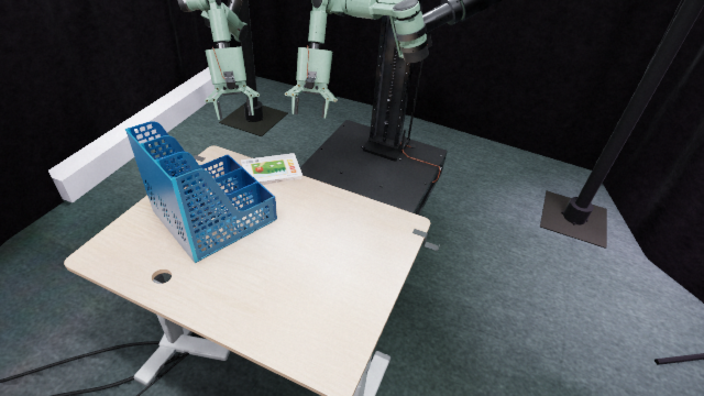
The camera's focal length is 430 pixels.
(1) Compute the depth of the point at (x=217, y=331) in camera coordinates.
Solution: Somewhere near 0.97 m.
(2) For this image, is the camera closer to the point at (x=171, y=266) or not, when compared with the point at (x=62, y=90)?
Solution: yes
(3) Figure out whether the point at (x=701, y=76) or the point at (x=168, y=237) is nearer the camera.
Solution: The point at (x=168, y=237) is the nearer one.
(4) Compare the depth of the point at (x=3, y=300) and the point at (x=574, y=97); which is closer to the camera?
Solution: I'd say the point at (x=3, y=300).
